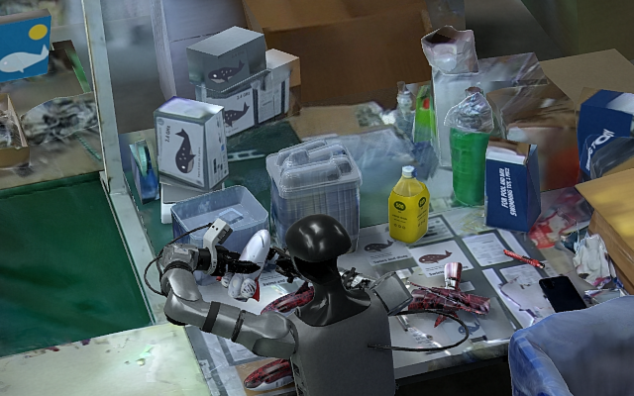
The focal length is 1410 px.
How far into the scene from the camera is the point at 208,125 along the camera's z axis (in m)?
3.615

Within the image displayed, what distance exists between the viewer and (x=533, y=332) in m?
3.115

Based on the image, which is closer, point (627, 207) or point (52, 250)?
point (627, 207)

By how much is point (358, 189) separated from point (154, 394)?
74.0 cm

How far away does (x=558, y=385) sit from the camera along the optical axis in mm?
2950

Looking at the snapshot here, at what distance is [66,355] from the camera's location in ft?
10.605

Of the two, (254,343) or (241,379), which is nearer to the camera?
(254,343)

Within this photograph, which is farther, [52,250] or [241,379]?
[52,250]

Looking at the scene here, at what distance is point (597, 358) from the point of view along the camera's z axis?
10.412 ft

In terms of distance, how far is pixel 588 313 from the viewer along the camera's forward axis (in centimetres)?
313.1

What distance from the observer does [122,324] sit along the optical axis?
337.8 centimetres

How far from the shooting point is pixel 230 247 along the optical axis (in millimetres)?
3429

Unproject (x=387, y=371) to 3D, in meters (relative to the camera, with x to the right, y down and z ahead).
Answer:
(0.146, 0.358, 2.900)

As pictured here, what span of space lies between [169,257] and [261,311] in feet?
1.628

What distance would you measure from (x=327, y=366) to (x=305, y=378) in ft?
0.173

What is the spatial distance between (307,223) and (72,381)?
2.449ft

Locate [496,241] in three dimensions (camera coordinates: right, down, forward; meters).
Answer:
(0.459, 0.110, 3.591)
